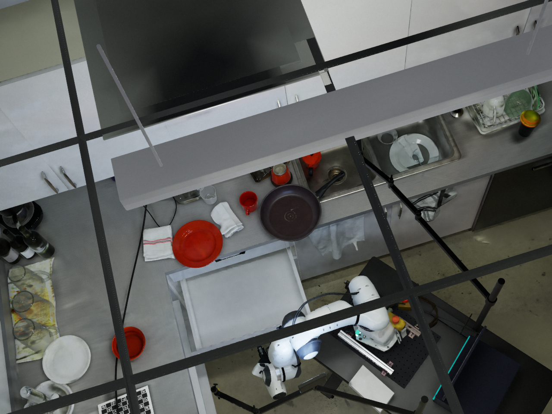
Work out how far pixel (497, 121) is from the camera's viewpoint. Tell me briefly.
Looking through the camera, pixel (497, 121) is about 3.71 m away.
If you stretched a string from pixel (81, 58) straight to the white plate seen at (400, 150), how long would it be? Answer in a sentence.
From pixel (81, 58) to the white plate seen at (400, 150) it is 1.95 m.
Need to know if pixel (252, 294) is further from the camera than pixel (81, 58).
yes
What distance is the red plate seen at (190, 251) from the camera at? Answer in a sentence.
The picture puts the red plate seen at (190, 251) at a depth of 3.58 m.
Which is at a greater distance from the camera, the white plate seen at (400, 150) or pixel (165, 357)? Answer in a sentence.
Seen from the camera, of the white plate seen at (400, 150) and pixel (165, 357) the further one is the white plate seen at (400, 150).
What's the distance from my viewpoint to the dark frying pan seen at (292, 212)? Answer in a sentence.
Measured from the camera, the dark frying pan seen at (292, 212) is 3.60 m away.
